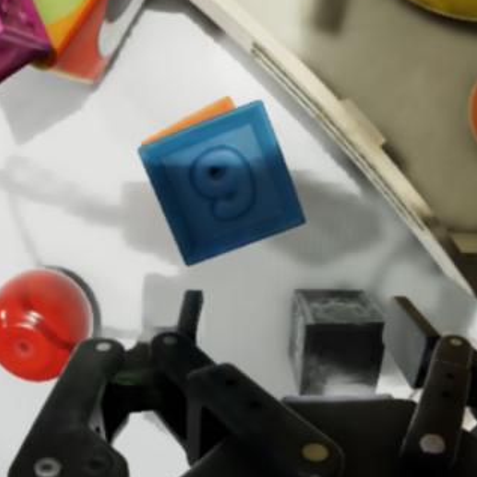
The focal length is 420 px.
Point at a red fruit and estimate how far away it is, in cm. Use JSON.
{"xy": [47, 312], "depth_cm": 23.6}
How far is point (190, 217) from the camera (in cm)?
17.4
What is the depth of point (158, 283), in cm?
29.7
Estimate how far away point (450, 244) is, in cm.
22.4
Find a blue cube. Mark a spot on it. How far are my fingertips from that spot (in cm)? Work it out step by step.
Where the fingertips would meet: at (294, 305), depth ≈ 17.1 cm
Blue cube: at (211, 206), depth ≈ 17.2 cm
Forward = object depth − fingertip depth = 17.2 − 17.1 = 0.1 cm
Right of the fingertips ≈ -3.5 cm
Down from the fingertips ≈ -4.1 cm
Total distance = √(forward² + right² + down²) = √(0.1² + (-3.5)² + (-4.1)²) = 5.4 cm
